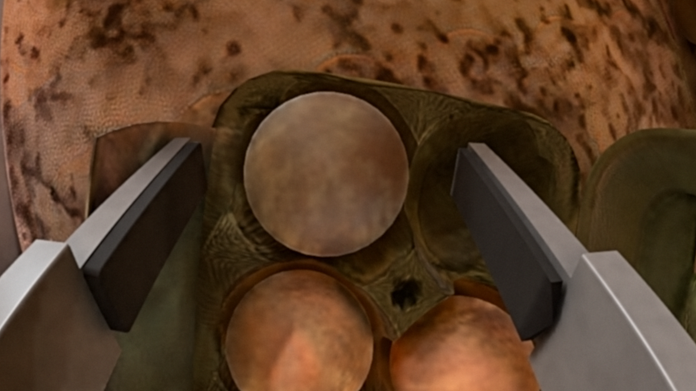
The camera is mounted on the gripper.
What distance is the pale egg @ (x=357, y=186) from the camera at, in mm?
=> ~71 millimeters
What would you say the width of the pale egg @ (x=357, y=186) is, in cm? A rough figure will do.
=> ~4 centimeters
